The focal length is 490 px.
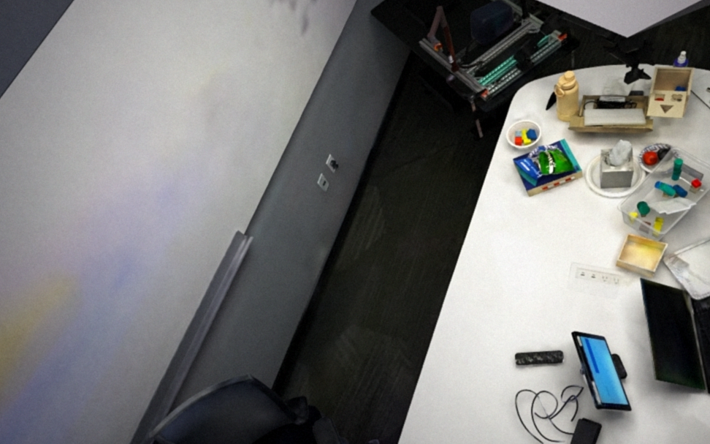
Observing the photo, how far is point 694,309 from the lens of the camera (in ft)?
5.674

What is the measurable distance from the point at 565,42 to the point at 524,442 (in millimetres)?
1875

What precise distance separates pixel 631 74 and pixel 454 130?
5.216ft

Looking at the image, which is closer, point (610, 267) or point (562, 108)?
point (610, 267)

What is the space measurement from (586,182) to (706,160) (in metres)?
0.446

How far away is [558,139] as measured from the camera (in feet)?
7.365

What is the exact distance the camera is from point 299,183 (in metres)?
2.865

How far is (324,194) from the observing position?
122.56 inches

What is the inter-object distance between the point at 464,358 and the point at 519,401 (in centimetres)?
25.2

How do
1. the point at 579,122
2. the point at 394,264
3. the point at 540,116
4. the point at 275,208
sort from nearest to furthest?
the point at 579,122 → the point at 540,116 → the point at 275,208 → the point at 394,264

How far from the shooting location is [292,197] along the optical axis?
282.5 cm

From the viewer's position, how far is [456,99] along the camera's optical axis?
331.2 cm

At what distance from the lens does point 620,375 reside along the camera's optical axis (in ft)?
5.560

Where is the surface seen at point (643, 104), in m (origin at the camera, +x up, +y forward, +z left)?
(0.517, 2.165, -1.274)

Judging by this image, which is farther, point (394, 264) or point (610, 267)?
point (394, 264)

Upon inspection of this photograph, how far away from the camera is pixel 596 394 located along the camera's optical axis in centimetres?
156.6

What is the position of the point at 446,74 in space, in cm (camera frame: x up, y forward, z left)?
(79.9, 266.6, -49.7)
